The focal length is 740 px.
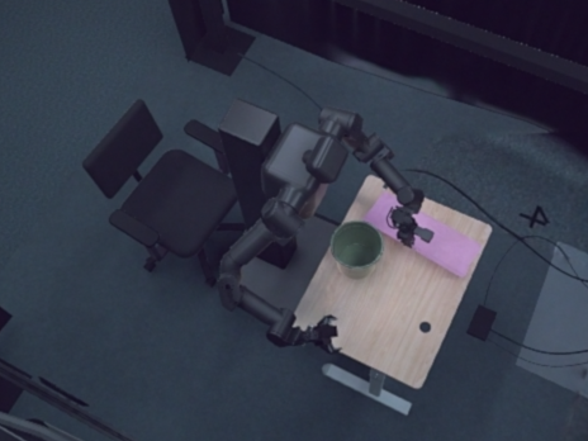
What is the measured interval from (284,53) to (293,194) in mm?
2089

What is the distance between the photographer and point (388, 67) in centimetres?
424.2

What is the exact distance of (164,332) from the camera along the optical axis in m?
3.784

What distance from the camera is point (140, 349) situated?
12.321ft

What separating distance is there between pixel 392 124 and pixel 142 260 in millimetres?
1578

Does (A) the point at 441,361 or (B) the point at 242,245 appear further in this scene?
(A) the point at 441,361

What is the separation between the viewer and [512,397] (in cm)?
354.3

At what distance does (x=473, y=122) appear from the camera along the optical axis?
13.750 ft

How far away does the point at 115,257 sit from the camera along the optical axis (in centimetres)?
397.4

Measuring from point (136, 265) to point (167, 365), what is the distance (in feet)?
1.893

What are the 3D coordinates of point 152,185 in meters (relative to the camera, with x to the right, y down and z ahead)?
(-0.688, -0.170, 3.632)

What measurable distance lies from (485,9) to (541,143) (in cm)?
92.9

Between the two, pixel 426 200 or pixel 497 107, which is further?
pixel 497 107

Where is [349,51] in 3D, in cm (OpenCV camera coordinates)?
(31.7, -97.3, 426.6)

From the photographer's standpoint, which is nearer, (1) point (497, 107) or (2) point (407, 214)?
(2) point (407, 214)

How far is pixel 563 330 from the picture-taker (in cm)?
366.2

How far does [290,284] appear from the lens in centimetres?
361.6
